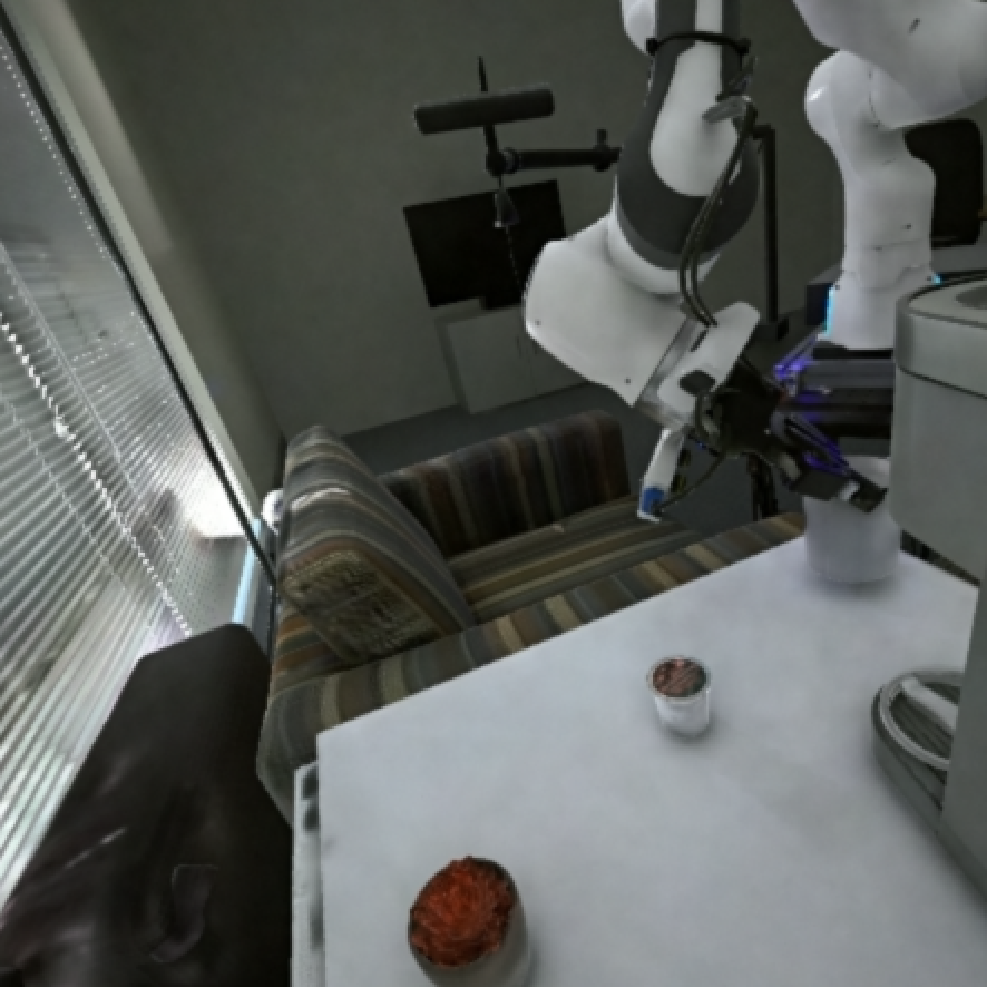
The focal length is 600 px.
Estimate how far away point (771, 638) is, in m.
0.548
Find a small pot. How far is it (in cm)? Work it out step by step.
Location: (464, 925)
Edges: (425, 883), (523, 981)
Span in pixels = sqrt((523 - 425)^2 + (981 - 883)^2) = 139 px
Physical span: about 7.5 cm
Distance = focal length * physical span / span in pixels = 600 * 7.5 / 139 = 32.4 cm
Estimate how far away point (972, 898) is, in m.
0.333
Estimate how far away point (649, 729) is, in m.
0.479
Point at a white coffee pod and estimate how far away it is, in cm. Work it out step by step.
Location: (676, 689)
Edges: (679, 655), (679, 736)
Span in pixels = 736 - 655 = 81 px
Physical span: about 6.2 cm
Distance = focal length * physical span / span in pixels = 600 * 6.2 / 81 = 45.9 cm
